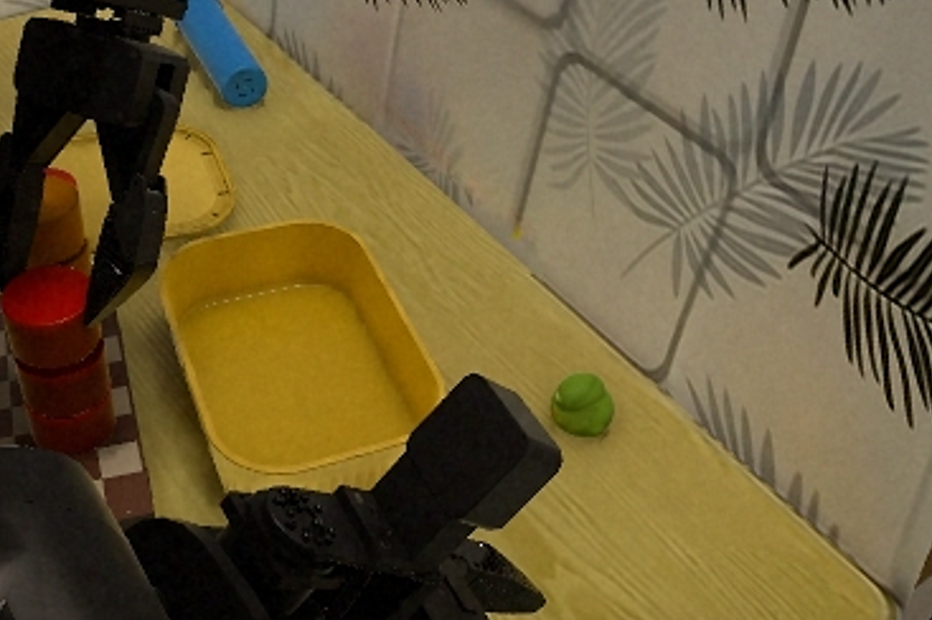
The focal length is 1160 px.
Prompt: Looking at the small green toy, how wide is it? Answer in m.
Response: Approximately 0.047 m

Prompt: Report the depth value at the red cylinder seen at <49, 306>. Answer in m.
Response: Approximately 0.683 m

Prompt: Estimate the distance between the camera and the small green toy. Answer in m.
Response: Approximately 0.830 m

